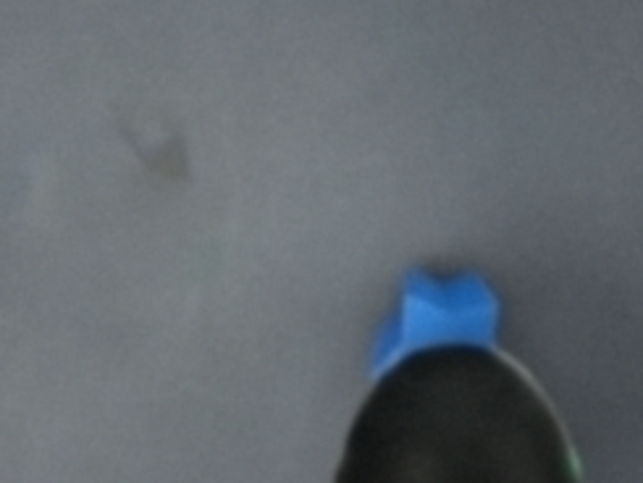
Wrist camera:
> Identify whichever of the surface at column 59, row 413 and the surface at column 489, row 129 lies farther from the camera.
The surface at column 59, row 413 is deeper.
> Identify whichever of the surface at column 526, row 334 and the surface at column 101, row 376 lies farther from the camera.
The surface at column 101, row 376 is deeper.
> Identify whichever of the surface at column 523, row 245 and the surface at column 198, row 389 lies farther from the camera.
The surface at column 198, row 389 is deeper.
> What's the as-the-crow-flies distance from the surface at column 59, row 413 to the surface at column 523, row 245? I need it in centimeters.
Just about 19.1 cm.
> Can you tell how far the surface at column 329, row 179 is from the camera? I need it in centimeters.
Estimated at 19.5 cm.
> How much is the distance from the surface at column 329, row 179 to the surface at column 526, row 334? I need it in centimeters.
About 9.8 cm apart.
